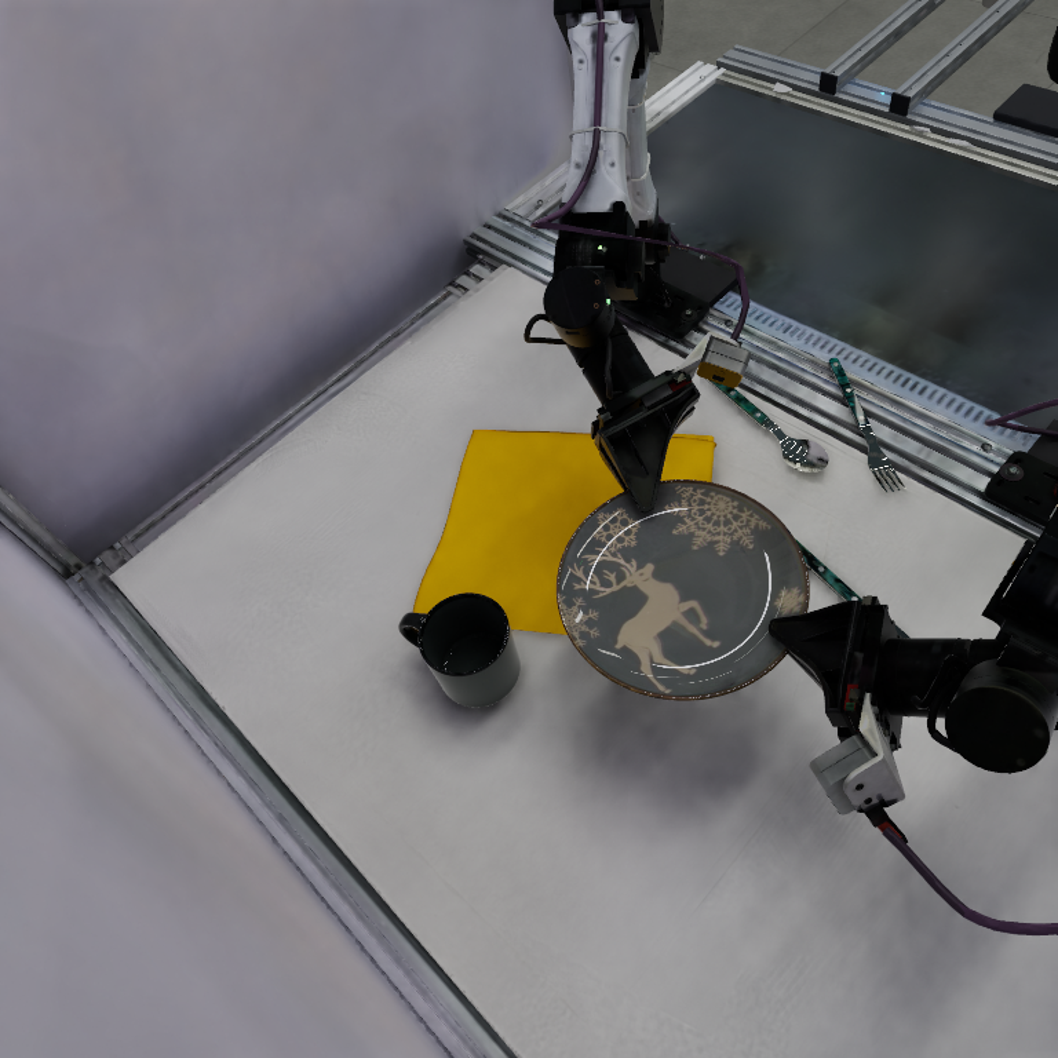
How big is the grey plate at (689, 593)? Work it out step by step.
Physical span ≈ 21.7 cm
Opposite edges: (556, 590), (809, 590)
Apparent span = 809 − 556 = 253 px
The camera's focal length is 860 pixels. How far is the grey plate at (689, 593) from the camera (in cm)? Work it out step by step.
Distance = focal length × physical span ÷ apparent span = 860 × 21.7 ÷ 253 = 73.8 cm
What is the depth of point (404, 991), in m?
0.759
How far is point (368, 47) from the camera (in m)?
1.058
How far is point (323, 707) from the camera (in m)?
0.916
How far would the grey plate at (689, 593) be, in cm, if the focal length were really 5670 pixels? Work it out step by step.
Distance = focal length × physical span ÷ apparent span = 5670 × 21.7 ÷ 253 = 486.3 cm
